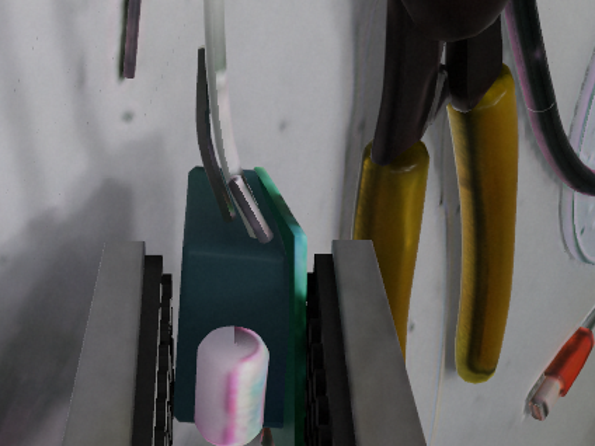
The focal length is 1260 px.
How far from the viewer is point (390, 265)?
0.209 meters

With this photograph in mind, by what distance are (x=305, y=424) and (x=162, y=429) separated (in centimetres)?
2.6

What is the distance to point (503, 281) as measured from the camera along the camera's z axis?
25.4 centimetres

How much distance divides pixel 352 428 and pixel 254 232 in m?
0.025

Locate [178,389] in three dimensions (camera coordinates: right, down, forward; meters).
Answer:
(-0.014, 0.019, 0.145)

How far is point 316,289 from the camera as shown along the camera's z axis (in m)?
0.138

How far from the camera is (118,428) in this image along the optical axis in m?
0.116

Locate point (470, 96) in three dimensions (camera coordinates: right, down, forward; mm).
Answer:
(28, -20, 206)

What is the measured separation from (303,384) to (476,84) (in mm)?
83

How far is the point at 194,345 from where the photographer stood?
141mm

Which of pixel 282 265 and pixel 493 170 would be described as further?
pixel 493 170

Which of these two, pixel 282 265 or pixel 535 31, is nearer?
pixel 282 265

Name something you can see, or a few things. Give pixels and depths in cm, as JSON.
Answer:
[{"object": "orange cable connector", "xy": [584, 344], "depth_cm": 34.5}, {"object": "green board", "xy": [253, 373], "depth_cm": 12.9}]

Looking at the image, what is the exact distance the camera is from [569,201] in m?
0.297

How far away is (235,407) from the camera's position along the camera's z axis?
0.429ft

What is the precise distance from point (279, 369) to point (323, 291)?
14 millimetres

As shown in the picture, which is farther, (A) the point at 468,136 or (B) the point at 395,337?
(A) the point at 468,136

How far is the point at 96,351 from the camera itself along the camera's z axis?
0.407 feet
